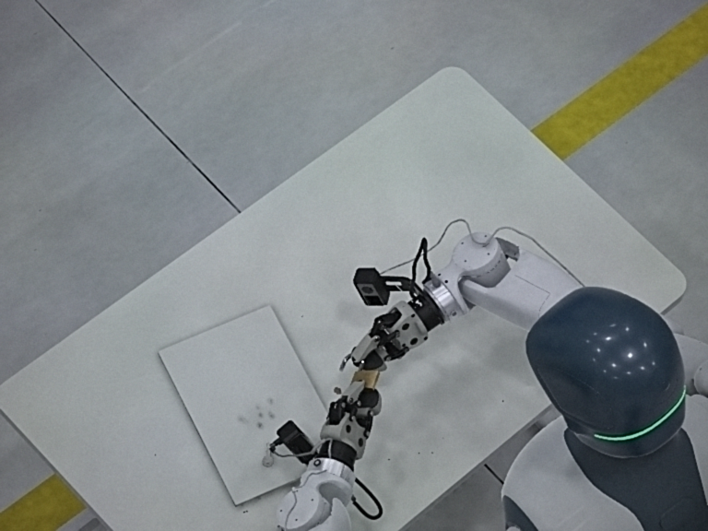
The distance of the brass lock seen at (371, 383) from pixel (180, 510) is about 0.37 m.
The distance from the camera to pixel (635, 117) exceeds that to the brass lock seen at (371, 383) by 1.16 m.
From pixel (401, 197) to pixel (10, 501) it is 0.96 m.
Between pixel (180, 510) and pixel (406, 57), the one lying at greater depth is pixel (406, 57).
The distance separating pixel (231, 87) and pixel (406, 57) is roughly 0.35 m.
